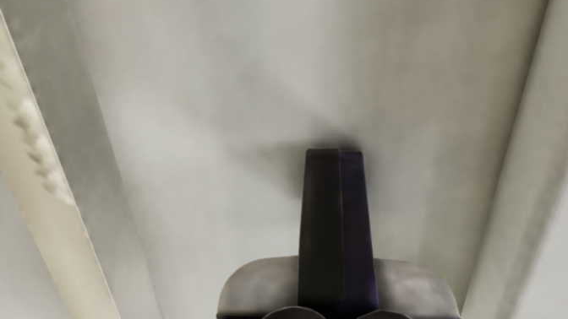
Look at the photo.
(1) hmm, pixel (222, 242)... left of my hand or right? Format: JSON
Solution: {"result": "left"}
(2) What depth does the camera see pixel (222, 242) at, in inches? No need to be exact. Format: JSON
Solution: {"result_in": 5}
